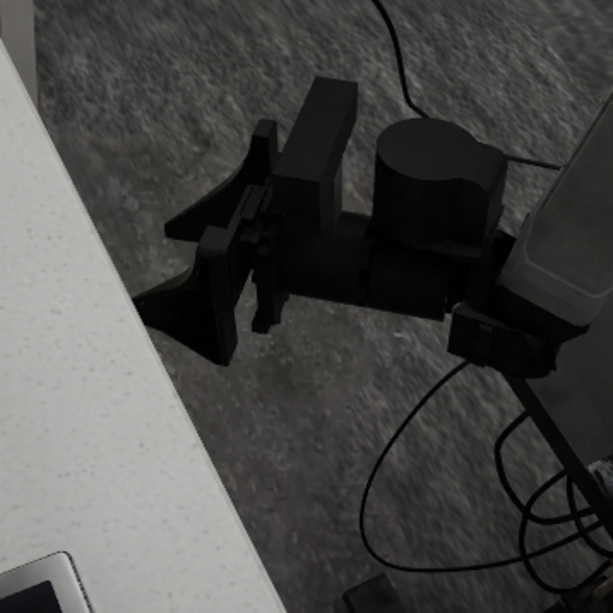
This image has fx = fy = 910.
The depth offset of the spot at (365, 65) relative to the spot at (228, 242) is 155.5cm.
The depth offset of the spot at (281, 487) relative to the spot at (190, 452) is 97.8cm.
The depth offset of the spot at (14, 5) relative to the spot at (86, 281) is 61.7cm.
The spot at (201, 67) lies at roughly 193.0cm from the camera.
The 3D distance between the spot at (228, 242) and the spot at (281, 487) comes to 93.0cm.
Taking depth into account, the spot at (14, 5) and the spot at (365, 65) are 111.6cm apart.
